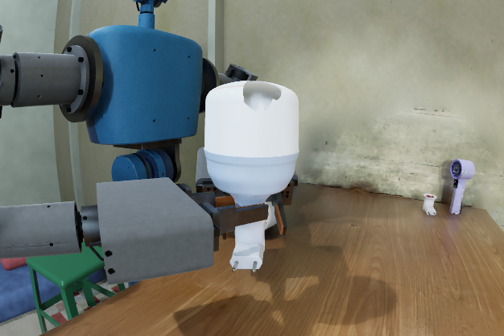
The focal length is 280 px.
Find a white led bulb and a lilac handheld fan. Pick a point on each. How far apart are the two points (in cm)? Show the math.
White led bulb: pixel (261, 120), depth ≈ 23.4 cm
Lilac handheld fan: pixel (459, 171), depth ≈ 59.6 cm
Offset in the image plane ≈ 63.0 cm
Depth offset = 59.6 - 23.4 = 36.2 cm
Total distance = √(offset in the image plane² + depth offset²) = √(63.0² + 36.2²) = 72.7 cm
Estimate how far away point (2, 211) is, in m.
0.188
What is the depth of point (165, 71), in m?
0.548
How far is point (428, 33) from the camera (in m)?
0.660
